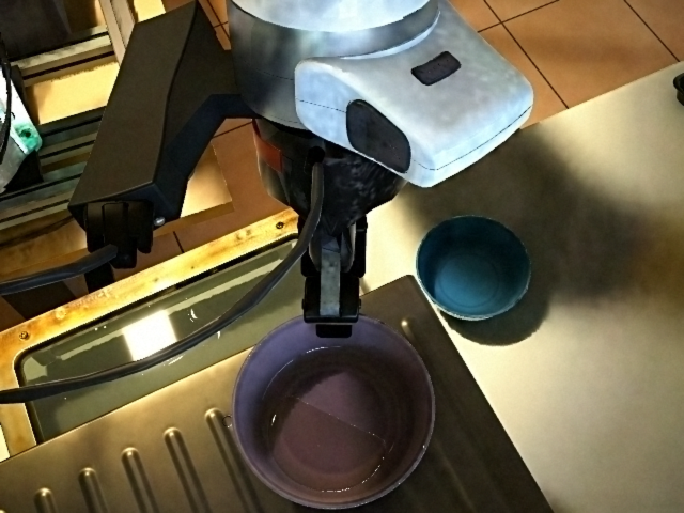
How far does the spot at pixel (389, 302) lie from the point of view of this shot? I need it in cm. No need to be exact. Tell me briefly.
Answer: Roughly 53 cm from the viewpoint.
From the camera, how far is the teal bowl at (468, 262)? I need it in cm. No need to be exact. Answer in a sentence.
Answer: That's 83 cm.
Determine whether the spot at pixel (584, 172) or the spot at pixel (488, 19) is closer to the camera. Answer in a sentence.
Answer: That's the spot at pixel (584, 172).
